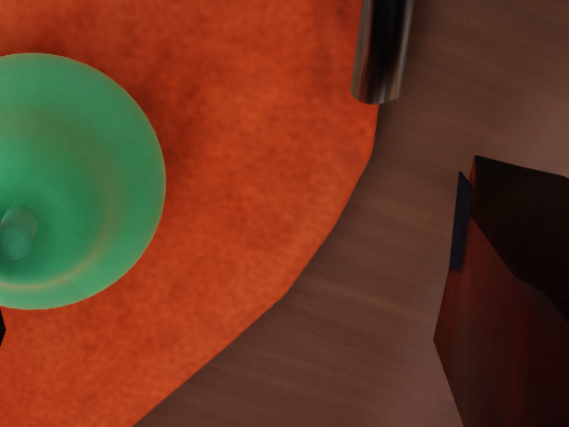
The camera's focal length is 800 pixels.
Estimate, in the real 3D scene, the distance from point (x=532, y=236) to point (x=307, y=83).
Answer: about 77 mm
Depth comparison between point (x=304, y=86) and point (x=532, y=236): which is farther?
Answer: point (x=304, y=86)
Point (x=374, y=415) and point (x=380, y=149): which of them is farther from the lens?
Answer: point (x=374, y=415)
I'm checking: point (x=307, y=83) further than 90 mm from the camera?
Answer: yes
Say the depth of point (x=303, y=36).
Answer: about 137 mm
